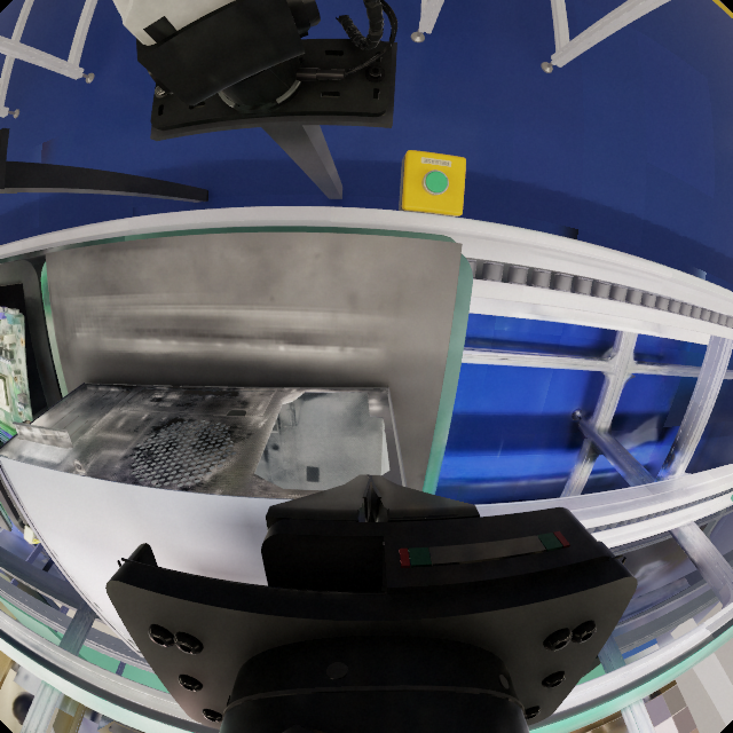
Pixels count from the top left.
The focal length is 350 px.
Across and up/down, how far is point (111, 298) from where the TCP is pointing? 10.3 in to the left / 3.8 in up
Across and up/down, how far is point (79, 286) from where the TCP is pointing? 12.2 in to the left / 4.5 in up
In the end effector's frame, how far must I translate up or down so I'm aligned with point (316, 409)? 0.8 in down
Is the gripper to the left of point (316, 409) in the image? No
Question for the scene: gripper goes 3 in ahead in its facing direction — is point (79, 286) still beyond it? Yes
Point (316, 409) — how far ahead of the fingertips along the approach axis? 7.4 in
